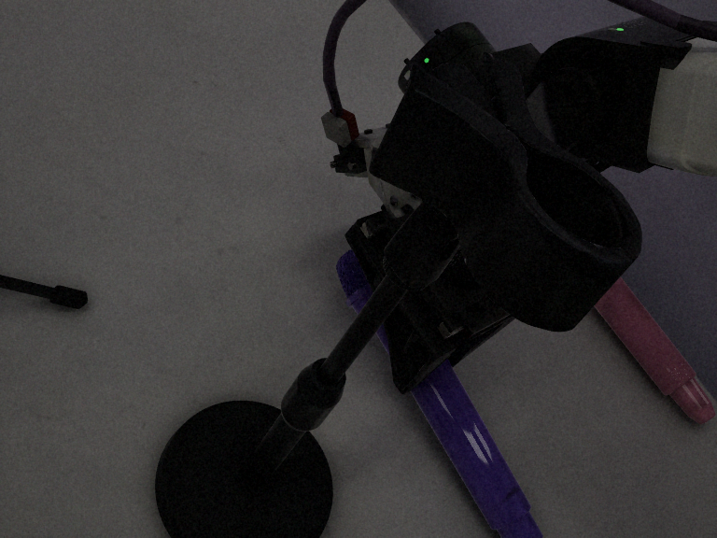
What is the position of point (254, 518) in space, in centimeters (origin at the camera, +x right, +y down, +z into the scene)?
(-6.2, 14.8, 49.9)

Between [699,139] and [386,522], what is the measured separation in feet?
1.040

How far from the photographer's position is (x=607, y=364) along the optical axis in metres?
0.713

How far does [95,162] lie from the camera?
2.062 ft

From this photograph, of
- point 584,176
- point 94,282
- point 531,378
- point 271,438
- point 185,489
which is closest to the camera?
point 584,176

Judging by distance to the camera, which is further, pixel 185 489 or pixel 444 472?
pixel 444 472

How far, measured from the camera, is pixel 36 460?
0.489m

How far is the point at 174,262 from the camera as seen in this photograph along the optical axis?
604 mm

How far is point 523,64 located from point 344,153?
0.143 meters

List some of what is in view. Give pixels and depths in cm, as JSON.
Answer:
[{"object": "black microphone stand", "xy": [46, 291], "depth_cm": 53.1}, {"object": "pink microphone", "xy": [687, 394], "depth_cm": 69.6}, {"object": "purple microphone", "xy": [506, 515], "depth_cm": 55.6}]

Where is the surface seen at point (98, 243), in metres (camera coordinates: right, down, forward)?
(-0.182, -0.018, 0.589)

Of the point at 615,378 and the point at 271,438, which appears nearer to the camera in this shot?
the point at 271,438

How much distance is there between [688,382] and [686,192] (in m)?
0.180

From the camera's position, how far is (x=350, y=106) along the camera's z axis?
2.553ft

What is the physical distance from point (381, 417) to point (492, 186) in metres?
0.344

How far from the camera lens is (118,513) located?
490 millimetres

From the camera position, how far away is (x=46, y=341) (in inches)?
20.99

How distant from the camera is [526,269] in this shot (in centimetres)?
27.0
